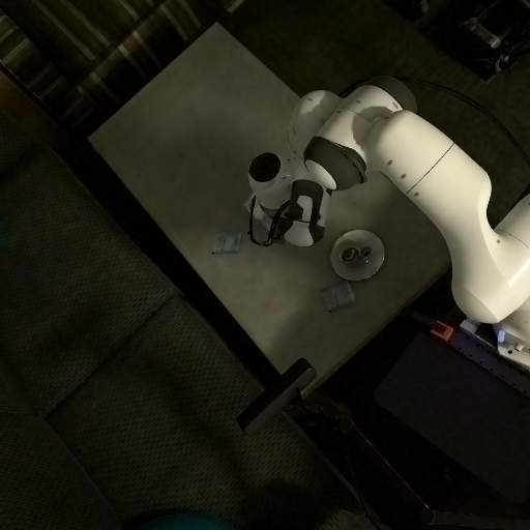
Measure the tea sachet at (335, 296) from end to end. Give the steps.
Actual size: about 7.8 cm
Endpoints: (324, 301), (351, 290)
Size in the image = sqrt((351 - 324)^2 + (301 - 290)^2) = 29 px
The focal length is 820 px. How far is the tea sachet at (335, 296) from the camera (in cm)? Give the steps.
Depth = focal length * actual size / size in the image = 820 * 7.8 / 29 = 220.6 cm
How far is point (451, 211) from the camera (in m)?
1.25
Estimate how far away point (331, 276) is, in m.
2.14
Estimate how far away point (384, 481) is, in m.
2.37
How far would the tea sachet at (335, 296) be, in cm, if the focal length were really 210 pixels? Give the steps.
Depth = focal length * actual size / size in the image = 210 * 7.8 / 29 = 56.5 cm
